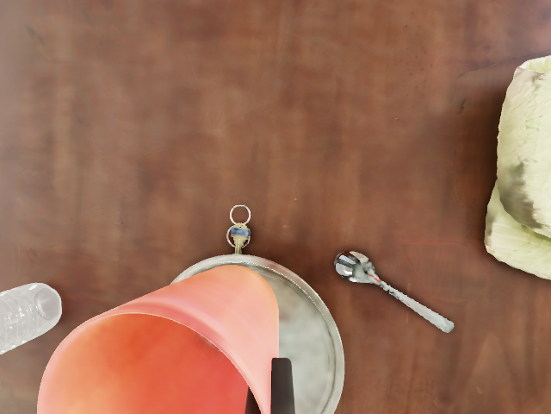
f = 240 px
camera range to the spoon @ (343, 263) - 23.1 cm
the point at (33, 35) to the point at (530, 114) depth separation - 13.1 cm
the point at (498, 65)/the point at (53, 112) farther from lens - the point at (53, 112)
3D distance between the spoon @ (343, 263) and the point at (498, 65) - 22.8 cm
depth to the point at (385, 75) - 23.0 cm
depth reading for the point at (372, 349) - 24.1 cm
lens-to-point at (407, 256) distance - 23.2 cm
